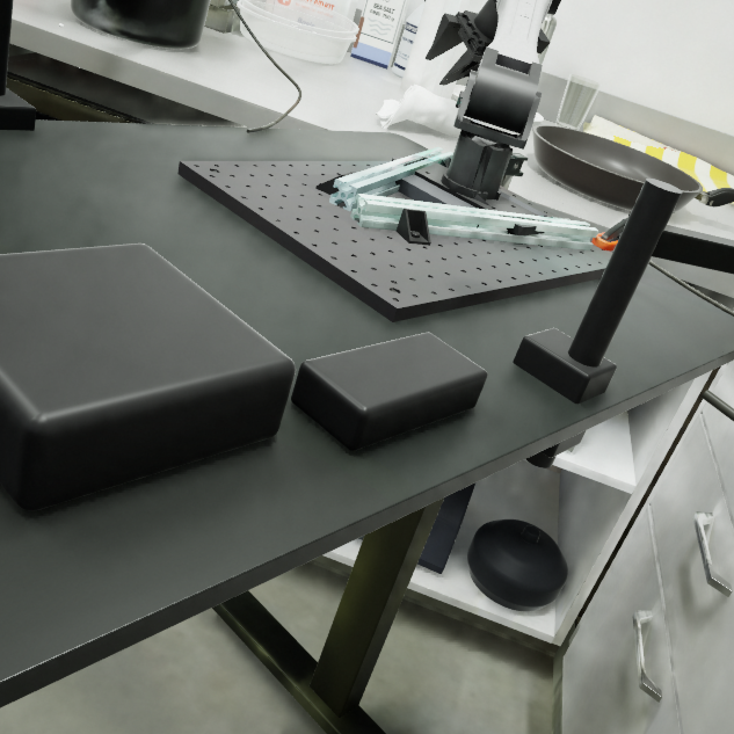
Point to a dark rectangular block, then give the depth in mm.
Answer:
(382, 399), 516 mm

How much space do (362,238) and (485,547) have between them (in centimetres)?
105.5

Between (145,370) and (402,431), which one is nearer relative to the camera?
(145,370)

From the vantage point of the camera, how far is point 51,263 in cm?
49.6

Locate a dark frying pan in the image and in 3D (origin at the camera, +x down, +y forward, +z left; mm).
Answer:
[571, 157], at (-343, 1398, -333)

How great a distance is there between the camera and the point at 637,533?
1488 millimetres

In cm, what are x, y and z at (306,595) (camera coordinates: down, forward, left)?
(47.1, 176.4, 12.4)

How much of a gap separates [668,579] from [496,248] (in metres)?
0.654

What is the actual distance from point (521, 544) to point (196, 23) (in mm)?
1153

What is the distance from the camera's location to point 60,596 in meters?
0.362

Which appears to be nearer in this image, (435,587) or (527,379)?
(527,379)

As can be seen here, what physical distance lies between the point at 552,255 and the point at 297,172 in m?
0.291

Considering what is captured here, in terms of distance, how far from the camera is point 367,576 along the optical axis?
1316 mm

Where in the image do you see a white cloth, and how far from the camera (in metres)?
(442, 117), 1.488 metres

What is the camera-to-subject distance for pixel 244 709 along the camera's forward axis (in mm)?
1485

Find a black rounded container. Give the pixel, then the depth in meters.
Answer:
(504,550), 1.692 meters

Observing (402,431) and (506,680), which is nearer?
(402,431)

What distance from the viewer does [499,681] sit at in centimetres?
171.0

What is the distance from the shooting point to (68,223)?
0.679 meters

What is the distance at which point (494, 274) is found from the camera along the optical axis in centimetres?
82.6

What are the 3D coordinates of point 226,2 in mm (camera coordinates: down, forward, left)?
(-770, 1811, 297)
